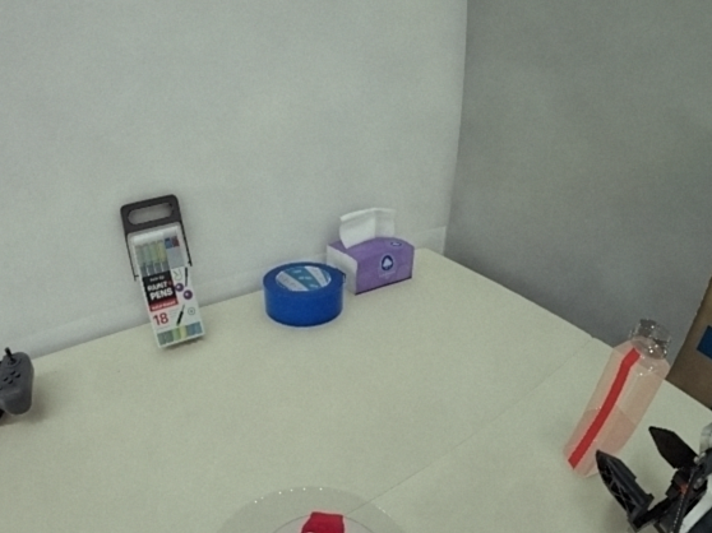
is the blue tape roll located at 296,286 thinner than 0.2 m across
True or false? true
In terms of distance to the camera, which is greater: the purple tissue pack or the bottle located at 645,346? purple tissue pack
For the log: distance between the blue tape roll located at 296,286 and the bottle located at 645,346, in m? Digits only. 0.486
